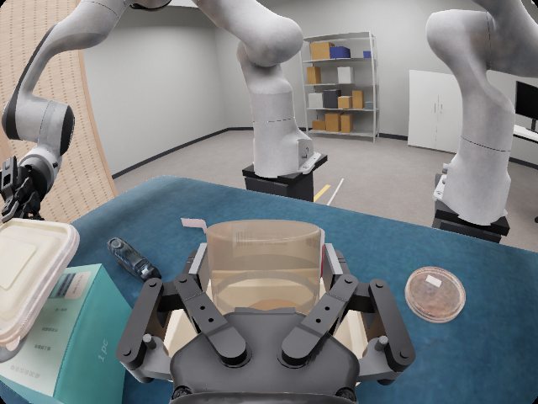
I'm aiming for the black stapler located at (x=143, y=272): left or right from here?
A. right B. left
B
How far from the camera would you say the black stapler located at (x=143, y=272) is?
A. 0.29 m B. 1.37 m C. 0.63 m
A
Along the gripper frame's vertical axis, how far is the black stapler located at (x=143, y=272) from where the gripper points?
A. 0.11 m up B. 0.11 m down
B
